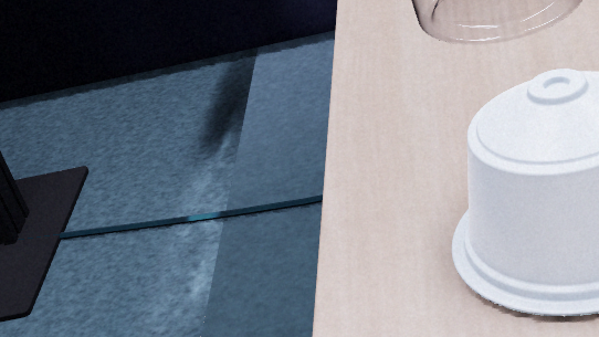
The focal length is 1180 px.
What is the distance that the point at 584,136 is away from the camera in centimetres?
21.3

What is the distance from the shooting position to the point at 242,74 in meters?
1.958

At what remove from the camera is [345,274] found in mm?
251

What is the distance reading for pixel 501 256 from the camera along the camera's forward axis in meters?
0.226

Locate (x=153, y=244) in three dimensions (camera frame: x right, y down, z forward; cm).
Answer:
(-19.2, 10.1, 158.2)

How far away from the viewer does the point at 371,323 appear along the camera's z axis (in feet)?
0.769

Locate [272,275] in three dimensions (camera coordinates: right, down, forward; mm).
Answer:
(-33, 131, 1447)

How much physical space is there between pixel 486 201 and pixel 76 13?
181.4cm

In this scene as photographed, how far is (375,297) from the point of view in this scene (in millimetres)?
241

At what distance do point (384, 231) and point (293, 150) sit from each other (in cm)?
143.7

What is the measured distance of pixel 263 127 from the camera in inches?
70.11

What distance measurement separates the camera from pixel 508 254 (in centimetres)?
22.4
